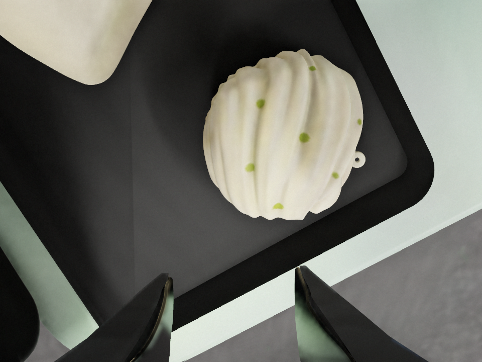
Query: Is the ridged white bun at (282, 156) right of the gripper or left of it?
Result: right
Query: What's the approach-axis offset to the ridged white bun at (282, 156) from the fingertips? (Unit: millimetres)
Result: 35
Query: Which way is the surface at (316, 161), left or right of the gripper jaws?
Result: right
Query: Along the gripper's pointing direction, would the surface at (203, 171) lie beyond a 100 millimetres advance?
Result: Nope
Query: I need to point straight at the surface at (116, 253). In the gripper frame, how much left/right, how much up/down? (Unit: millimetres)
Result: left by 47, down by 28
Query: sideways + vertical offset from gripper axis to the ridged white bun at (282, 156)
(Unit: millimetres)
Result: right by 15, up by 23
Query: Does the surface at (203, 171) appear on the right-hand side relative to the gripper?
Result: Nope
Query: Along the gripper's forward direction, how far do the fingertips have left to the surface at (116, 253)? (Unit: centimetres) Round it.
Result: 7
